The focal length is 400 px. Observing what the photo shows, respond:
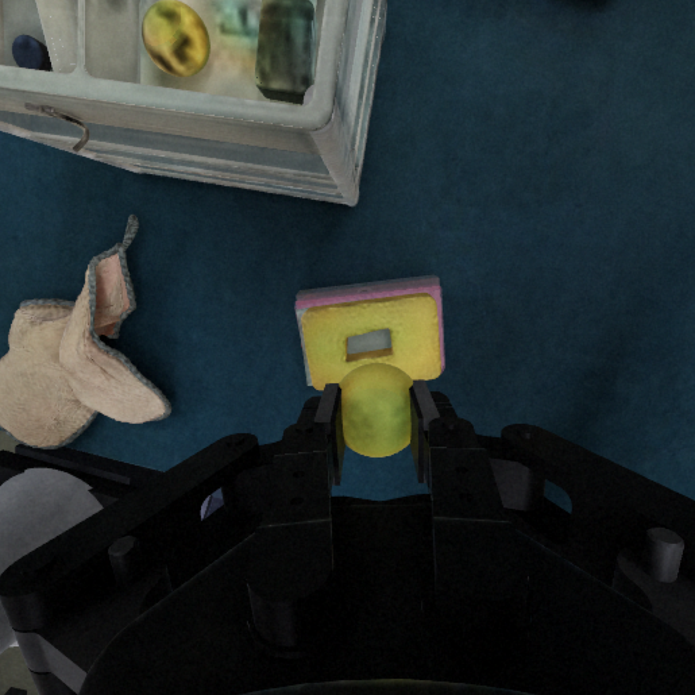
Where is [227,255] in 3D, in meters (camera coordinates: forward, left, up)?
(0.400, 0.118, 0.088)

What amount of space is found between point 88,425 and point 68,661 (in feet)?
1.507

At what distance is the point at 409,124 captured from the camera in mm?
363

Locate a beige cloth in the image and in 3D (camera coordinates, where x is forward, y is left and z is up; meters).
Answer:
(58, 354), at (0.391, 0.281, -0.008)

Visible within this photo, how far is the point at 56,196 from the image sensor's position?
39.6 centimetres

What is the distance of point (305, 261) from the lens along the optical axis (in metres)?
0.397

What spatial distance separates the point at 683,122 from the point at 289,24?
371 mm

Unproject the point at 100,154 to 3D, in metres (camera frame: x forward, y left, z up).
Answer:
(0.316, 0.189, 0.146)

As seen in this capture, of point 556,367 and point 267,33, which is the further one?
point 556,367

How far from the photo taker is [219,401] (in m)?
0.441

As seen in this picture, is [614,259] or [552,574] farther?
[614,259]

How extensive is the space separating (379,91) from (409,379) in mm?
313

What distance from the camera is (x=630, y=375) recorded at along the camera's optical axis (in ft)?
1.334

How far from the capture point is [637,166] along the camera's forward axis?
0.360 metres

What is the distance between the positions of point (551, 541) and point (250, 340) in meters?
0.364

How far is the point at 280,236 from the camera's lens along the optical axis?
39.3 cm

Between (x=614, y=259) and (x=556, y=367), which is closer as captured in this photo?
(x=614, y=259)

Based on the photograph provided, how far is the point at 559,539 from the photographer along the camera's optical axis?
0.093 m
